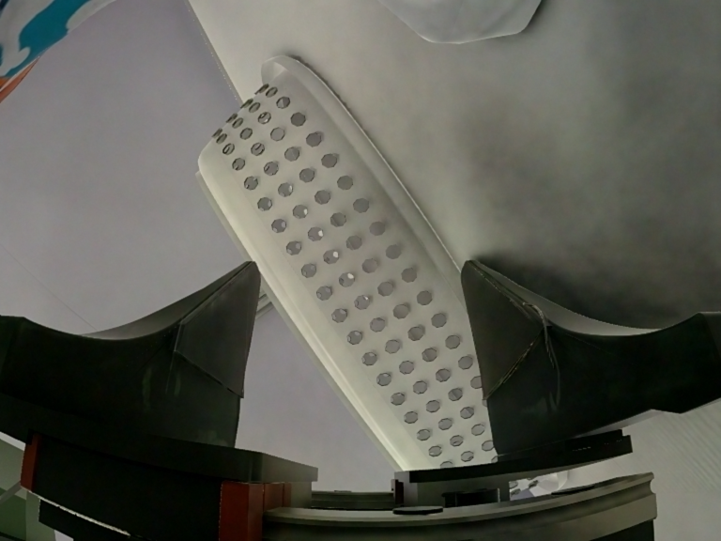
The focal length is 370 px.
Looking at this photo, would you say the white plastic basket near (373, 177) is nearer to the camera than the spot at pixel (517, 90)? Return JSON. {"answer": false}
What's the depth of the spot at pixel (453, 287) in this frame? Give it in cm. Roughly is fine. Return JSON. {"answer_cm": 17}
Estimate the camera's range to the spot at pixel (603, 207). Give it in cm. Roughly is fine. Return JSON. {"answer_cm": 7}
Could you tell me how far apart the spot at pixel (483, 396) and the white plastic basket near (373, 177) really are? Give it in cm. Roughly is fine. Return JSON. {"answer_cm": 11}
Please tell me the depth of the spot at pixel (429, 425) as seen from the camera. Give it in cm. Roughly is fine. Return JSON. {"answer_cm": 19}
